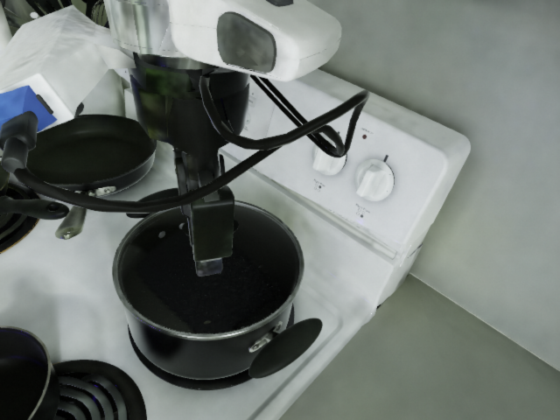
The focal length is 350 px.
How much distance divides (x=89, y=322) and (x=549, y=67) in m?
0.64

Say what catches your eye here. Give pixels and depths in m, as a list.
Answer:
- stove knob (375, 171): 0.423 m

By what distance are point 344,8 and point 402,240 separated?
34.7 centimetres

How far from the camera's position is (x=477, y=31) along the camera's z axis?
0.42 meters

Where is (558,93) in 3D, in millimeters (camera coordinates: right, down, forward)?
(306, -128, 387)

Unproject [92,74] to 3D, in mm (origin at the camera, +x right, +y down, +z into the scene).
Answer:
(-94, -68, 177)

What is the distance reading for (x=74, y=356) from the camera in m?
0.45

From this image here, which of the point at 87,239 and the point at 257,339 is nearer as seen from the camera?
the point at 257,339

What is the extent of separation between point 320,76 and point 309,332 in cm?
36.5

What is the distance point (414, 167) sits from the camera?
419mm

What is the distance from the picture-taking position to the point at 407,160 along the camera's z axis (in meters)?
0.42

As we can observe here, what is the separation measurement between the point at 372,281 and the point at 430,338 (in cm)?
12.2

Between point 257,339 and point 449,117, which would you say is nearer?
point 257,339

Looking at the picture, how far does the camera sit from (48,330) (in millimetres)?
469

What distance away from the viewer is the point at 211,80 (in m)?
0.20

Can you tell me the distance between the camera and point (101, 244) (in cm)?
59.7

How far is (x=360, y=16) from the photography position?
50.6 cm

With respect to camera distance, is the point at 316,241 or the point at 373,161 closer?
the point at 373,161
